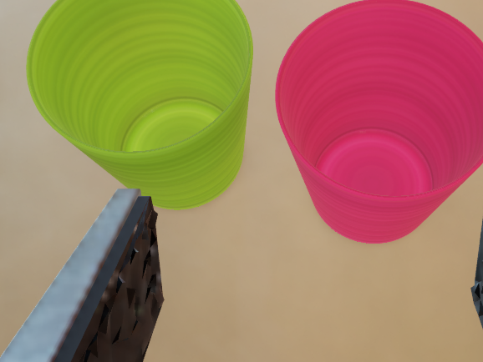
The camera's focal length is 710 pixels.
Which way is the green plastic cup located at <124, 67>, left or right of the gripper jaws? Reply in plain English.
Answer: That's left.
Estimate the left/right move needed to align the gripper with the spot at <450, 339>. Reply in plain English.
Answer: Roughly 2.1 inches right for the spot at <450, 339>.
What vertical offset, in the gripper frame, lies between the spot at <450, 339> and the gripper's approach axis? Reply in plain English.
Answer: You need 4.5 inches down.
Quick sanity check: is the pink plastic cup located at <372, 154> closer than 20 inches to the end effector tips? Return a boolean.
Answer: True
Camera view: the spot at <251, 218> left or right of the gripper? Reply in plain English.
Answer: My answer: left.
In gripper-forward terms, how far away is the green plastic cup located at <124, 67> from the tips? Reply in plain English.
Answer: Approx. 6.8 inches.
